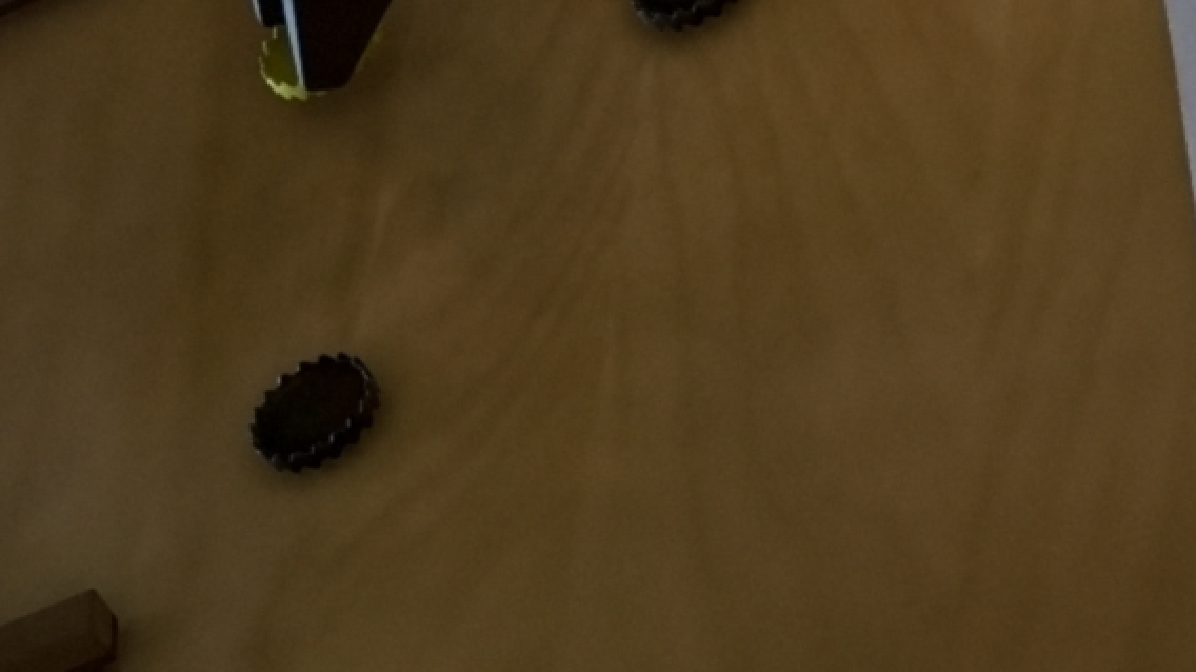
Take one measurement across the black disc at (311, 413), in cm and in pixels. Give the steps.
True size ~ 3.2 cm
Edge pixels: (260, 454), (370, 369)
Size in the image = sqrt((370 - 260)**2 + (454 - 369)**2) = 139 px
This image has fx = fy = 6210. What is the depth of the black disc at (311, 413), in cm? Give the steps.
Distance from the camera = focal length * true size / size in the image = 6210 * 3.2 / 139 = 143.0 cm
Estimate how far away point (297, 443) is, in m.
1.43
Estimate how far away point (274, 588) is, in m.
1.40
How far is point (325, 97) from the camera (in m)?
1.53
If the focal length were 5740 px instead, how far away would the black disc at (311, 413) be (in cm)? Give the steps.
Distance from the camera = focal length * true size / size in the image = 5740 * 3.2 / 139 = 132.1 cm
